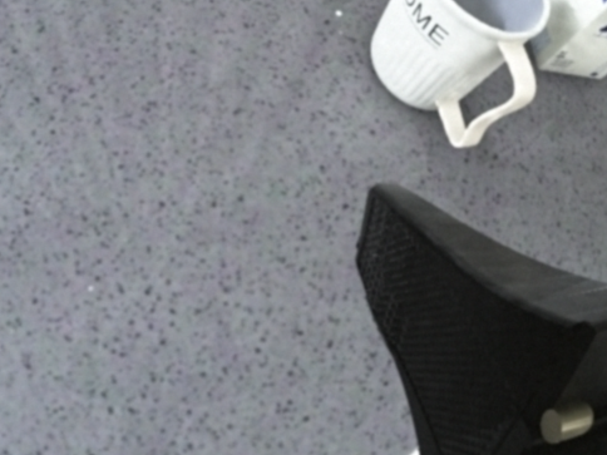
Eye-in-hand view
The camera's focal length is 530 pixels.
Estimate depth: the white cup at pixel (x=450, y=15). 24.2 centimetres
Estimate the distance that separates the white cup at pixel (x=450, y=15) and the surface at (x=167, y=301). 20.3 centimetres
How much distance separates the camera from the surface at (x=207, y=223)? 27.9 centimetres
At what distance from the camera does the surface at (x=499, y=262) appear? 8.6 centimetres
What is the distance between the camera and the surface at (x=404, y=35)? 28.0 centimetres
